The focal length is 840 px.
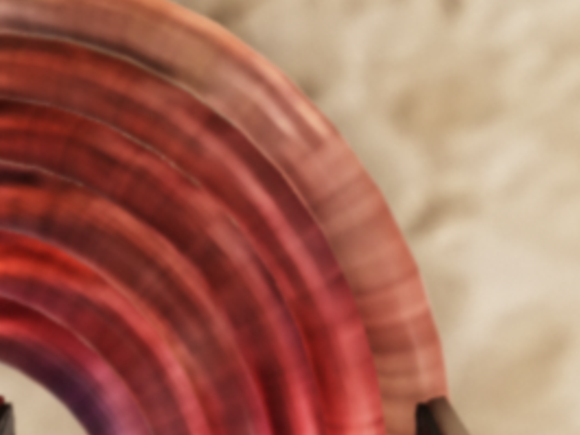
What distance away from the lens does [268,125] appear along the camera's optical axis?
167mm

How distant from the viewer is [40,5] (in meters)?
0.171

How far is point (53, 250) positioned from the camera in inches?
7.19

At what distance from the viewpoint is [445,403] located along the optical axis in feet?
0.553

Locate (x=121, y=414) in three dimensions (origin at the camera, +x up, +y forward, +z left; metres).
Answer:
(-0.041, 0.182, 0.036)

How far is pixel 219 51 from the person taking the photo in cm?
16.6

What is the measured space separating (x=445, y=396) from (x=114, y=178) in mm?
80

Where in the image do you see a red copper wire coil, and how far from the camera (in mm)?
(213, 394), 176 mm

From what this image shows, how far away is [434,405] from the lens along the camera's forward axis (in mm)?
167

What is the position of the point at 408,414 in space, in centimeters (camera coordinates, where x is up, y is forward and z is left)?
(-3.8, 17.1, -2.3)

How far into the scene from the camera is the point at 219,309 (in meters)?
0.176

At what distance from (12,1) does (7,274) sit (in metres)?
0.059

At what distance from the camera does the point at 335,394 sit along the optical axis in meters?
0.173

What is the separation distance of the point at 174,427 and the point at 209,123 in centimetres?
6.4
